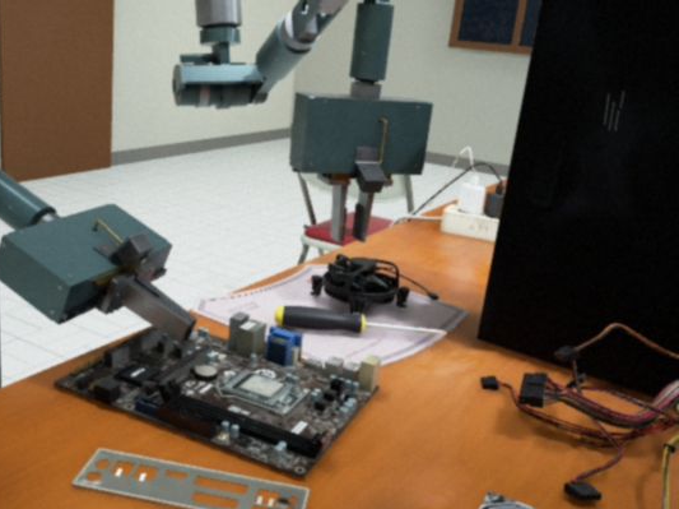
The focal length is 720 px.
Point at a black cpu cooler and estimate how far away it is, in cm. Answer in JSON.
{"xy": [358, 277], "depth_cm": 84.5}
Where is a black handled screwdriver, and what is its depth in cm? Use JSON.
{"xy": [325, 320], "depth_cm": 78.0}
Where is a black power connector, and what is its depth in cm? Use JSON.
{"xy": [581, 487], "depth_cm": 53.9}
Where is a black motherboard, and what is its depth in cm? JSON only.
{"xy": [273, 366], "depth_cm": 69.7}
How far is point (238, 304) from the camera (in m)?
0.849
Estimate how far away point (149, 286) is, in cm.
67.4
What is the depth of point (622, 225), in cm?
68.8
